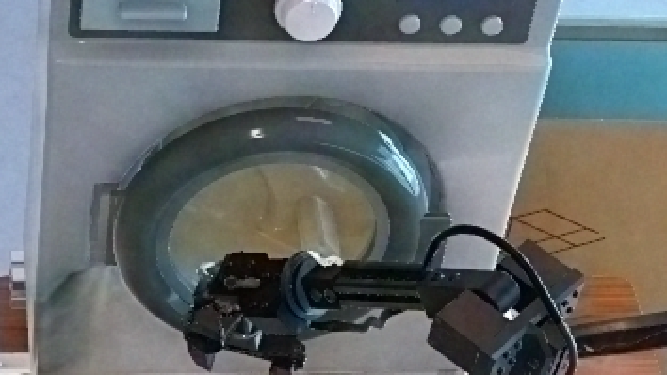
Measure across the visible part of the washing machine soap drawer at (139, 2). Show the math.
Real size ≈ 10.2 cm
Edge pixels: (81, 1), (220, 4)
Size in pixels = √((220 − 81)² + (4 − 1)²) = 139 px
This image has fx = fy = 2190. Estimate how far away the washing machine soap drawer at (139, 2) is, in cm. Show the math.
Depth = focal length × real size ÷ size in pixels = 2190 × 10.2 ÷ 139 = 160.7 cm
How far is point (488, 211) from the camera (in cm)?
178.6
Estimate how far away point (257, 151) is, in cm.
166.9
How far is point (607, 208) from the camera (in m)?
2.079
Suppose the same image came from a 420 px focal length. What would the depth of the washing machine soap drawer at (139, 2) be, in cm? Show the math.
Depth = focal length × real size ÷ size in pixels = 420 × 10.2 ÷ 139 = 30.8 cm
